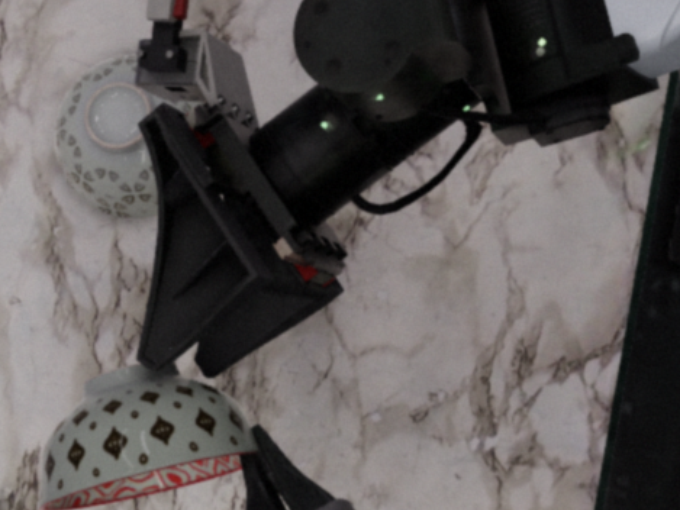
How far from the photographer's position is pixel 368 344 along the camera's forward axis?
102.5 centimetres

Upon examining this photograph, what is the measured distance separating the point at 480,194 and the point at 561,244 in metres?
0.07

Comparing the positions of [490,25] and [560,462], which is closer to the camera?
[490,25]

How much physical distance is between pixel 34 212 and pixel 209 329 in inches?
15.03

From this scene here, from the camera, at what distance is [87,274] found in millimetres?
1053

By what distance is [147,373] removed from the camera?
0.74 m

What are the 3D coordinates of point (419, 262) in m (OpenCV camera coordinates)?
(0.054, 0.005, 1.031)

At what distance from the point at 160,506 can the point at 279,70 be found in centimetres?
31.5

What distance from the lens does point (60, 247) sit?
1.06 meters

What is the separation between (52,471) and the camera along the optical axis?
72.4 centimetres

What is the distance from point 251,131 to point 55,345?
13.22 inches

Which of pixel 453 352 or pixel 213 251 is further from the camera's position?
pixel 453 352

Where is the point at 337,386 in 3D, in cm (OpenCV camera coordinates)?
(-0.2, 8.9, 102.2)

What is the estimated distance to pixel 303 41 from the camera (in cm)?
66.4

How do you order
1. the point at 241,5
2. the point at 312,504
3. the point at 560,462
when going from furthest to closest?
the point at 241,5 → the point at 560,462 → the point at 312,504

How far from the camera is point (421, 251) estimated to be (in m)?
1.03

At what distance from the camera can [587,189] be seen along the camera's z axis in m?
1.03
